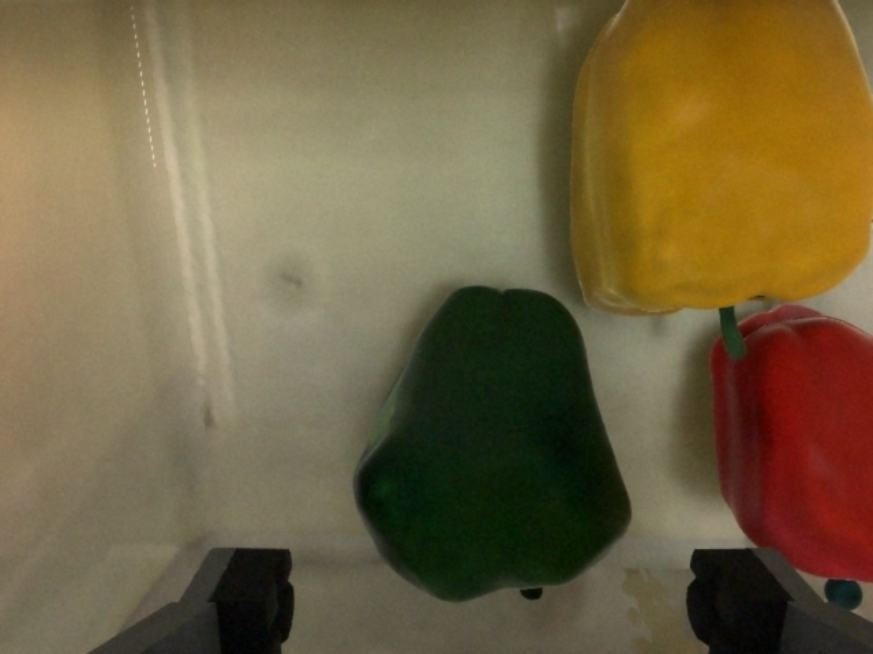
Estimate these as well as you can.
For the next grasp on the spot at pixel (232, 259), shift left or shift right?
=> left
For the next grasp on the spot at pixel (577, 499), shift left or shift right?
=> right
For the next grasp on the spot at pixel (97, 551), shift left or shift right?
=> left
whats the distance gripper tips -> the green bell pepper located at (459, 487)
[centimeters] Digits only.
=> 3.8
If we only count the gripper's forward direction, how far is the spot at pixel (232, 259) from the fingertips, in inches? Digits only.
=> 3.8
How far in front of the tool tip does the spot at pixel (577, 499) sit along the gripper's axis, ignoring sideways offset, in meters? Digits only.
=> 0.031
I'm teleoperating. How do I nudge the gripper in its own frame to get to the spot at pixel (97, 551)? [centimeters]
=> 10.7 to the left, then 2.7 down, then 4.5 forward
